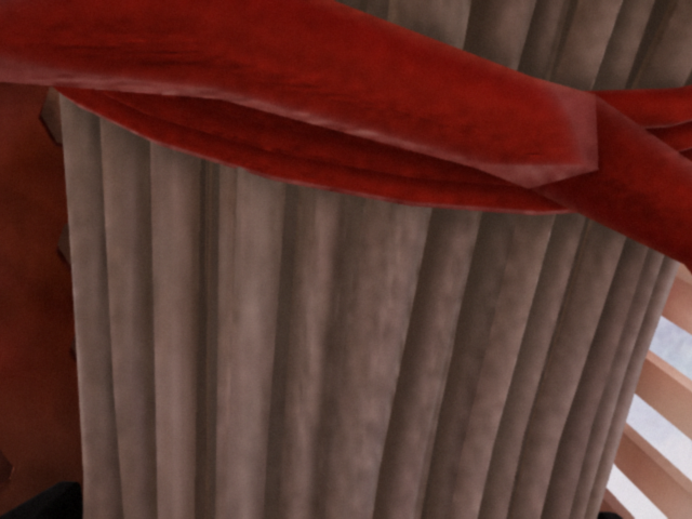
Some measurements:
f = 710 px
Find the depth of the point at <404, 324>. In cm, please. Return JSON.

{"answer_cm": 5.8}

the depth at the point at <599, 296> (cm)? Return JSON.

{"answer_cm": 6.3}

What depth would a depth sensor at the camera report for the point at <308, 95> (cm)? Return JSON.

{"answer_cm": 3.4}

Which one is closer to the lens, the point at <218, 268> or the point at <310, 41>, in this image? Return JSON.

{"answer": "point at <310, 41>"}

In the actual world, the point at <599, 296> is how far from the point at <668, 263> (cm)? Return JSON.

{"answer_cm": 2.0}

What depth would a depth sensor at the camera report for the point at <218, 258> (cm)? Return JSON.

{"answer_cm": 6.2}

